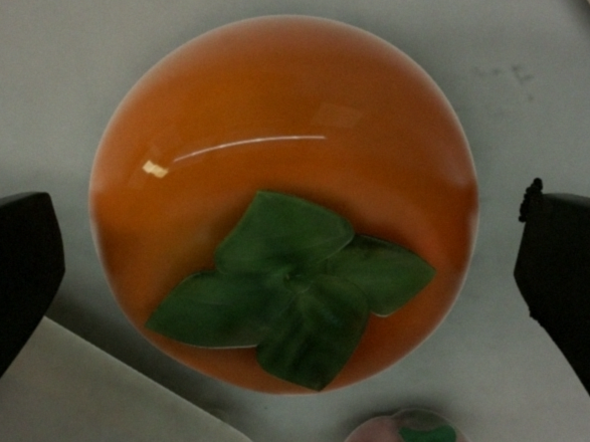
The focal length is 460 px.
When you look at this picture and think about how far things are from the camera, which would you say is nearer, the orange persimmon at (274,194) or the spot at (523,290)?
orange persimmon at (274,194)
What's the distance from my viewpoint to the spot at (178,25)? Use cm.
11.0
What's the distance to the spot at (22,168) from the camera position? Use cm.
13.7
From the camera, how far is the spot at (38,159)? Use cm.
13.5
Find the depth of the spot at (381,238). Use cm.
8.2
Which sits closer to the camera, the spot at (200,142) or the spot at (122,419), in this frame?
spot at (200,142)
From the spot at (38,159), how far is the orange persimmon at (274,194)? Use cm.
10.0
